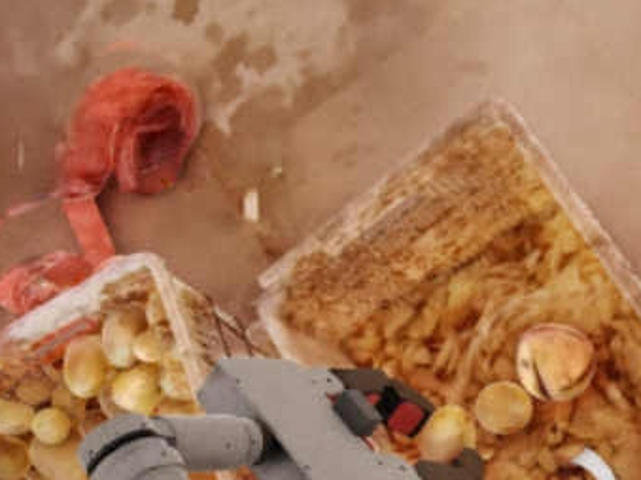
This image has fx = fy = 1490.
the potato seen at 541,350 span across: 0.08 m
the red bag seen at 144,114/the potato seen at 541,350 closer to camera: The potato
